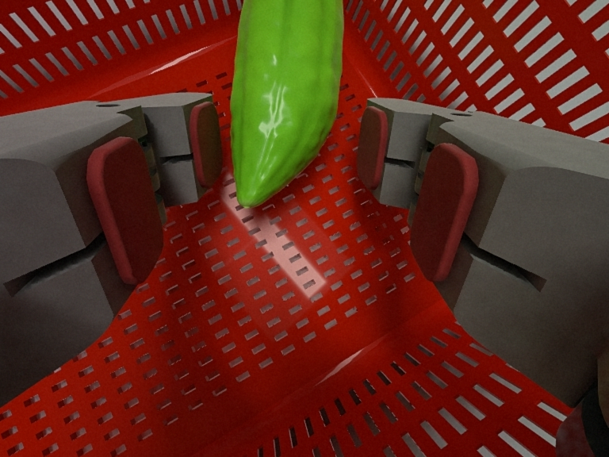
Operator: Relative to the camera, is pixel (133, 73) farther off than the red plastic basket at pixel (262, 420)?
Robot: Yes.
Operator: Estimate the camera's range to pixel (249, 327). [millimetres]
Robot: 138 millimeters.
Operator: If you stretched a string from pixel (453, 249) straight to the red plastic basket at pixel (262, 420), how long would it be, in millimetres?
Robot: 118 millimeters.
